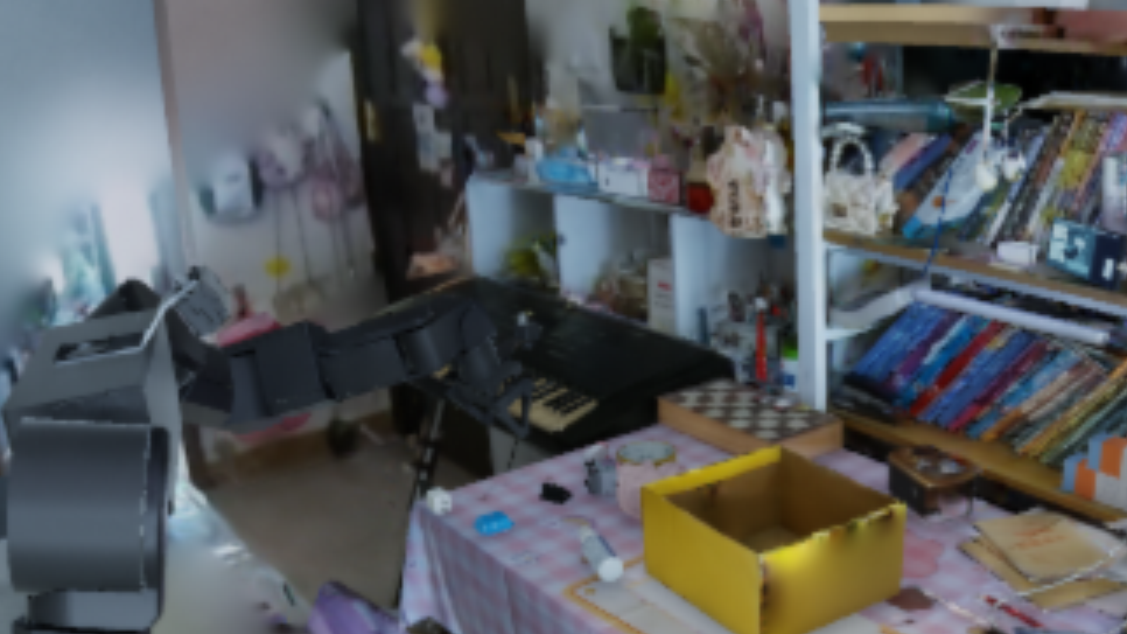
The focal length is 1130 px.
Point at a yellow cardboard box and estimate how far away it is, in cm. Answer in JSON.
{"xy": [778, 555], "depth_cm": 115.7}
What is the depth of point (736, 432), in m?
1.68
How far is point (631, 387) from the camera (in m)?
1.87
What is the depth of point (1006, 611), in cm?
122.5
